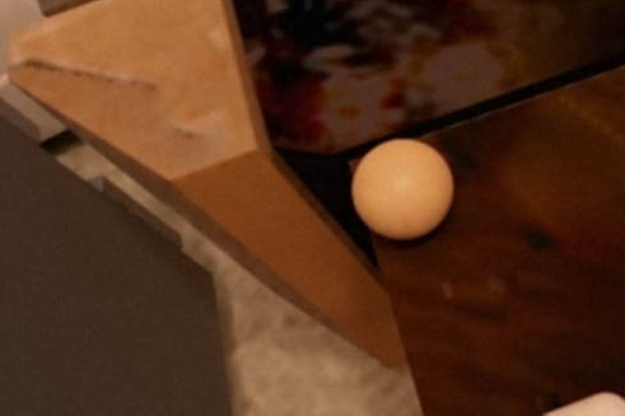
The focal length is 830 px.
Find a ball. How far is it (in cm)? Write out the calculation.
Position in the image: (400, 197)
Edges: (352, 189), (453, 189)
Apparent span = 453 - 352 = 101 px
Real span ≈ 4.7 cm
Distance from the camera = focal length * real span / apparent span = 830 * 4.7 / 101 = 38.6 cm
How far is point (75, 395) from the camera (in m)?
0.591
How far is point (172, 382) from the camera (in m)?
0.737
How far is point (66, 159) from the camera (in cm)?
114.3
